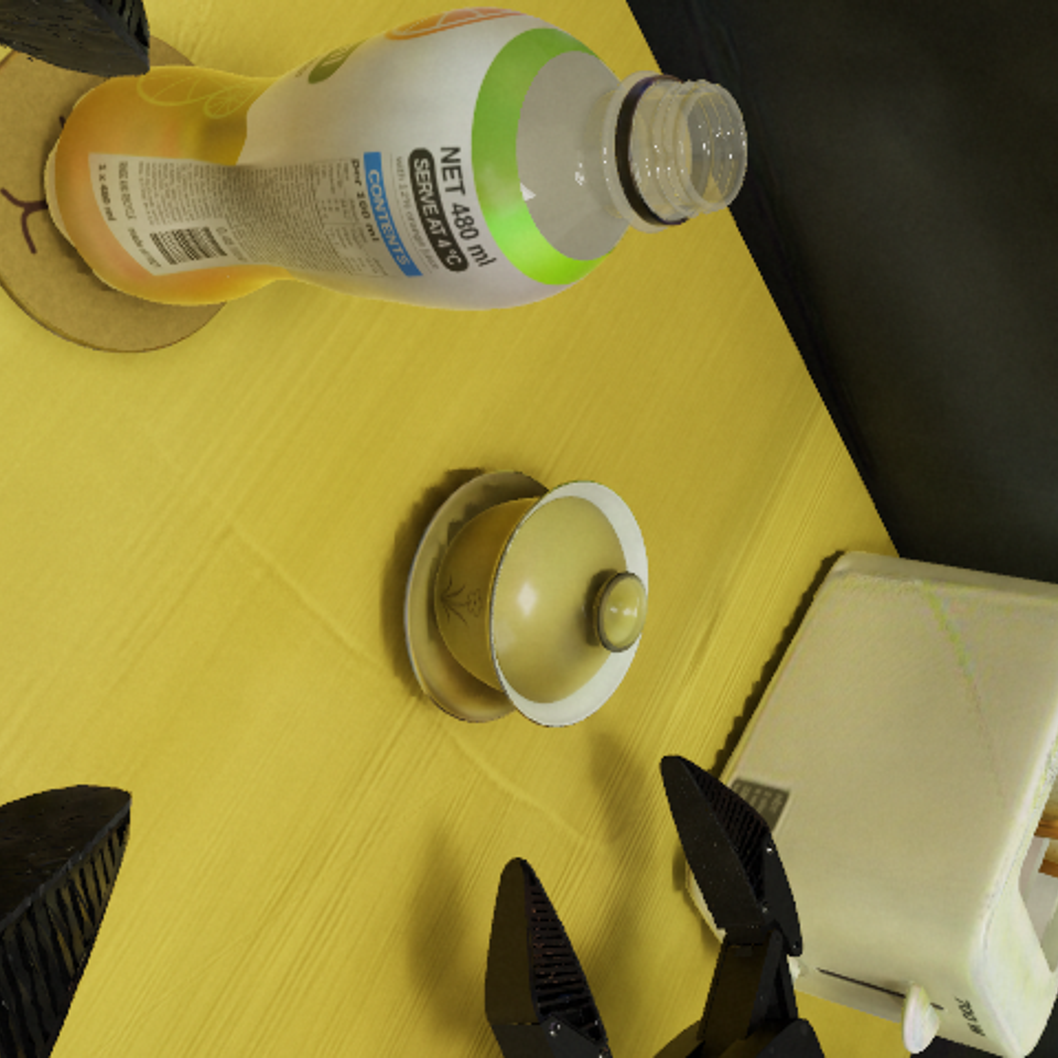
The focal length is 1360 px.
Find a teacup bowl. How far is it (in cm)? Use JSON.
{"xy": [470, 556], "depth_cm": 49.1}
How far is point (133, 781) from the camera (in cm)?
43.4
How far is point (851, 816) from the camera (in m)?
0.648
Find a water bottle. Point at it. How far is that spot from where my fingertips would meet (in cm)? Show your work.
Where the fingertips would meet: at (176, 438), depth ≈ 20.1 cm
Water bottle: at (353, 203), depth ≈ 29.9 cm
Ahead = object depth - fingertip depth = 29.9 - 20.1 = 9.8 cm
Right of the fingertips ≈ 0.9 cm
Down from the fingertips ≈ -5.8 cm
Distance = sqrt(ahead^2 + right^2 + down^2) = sqrt(9.8^2 + 0.9^2 + (-5.8)^2) = 11.4 cm
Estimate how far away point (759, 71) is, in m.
0.653
